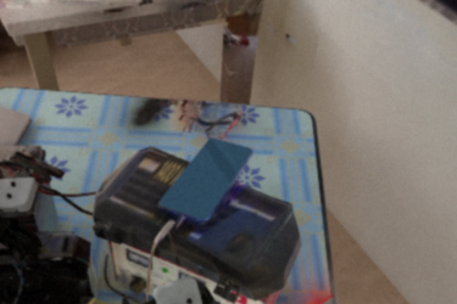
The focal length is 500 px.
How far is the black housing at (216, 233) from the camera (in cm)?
80.3
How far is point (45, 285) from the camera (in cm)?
92.2
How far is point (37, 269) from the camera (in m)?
0.91
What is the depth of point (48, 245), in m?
0.79
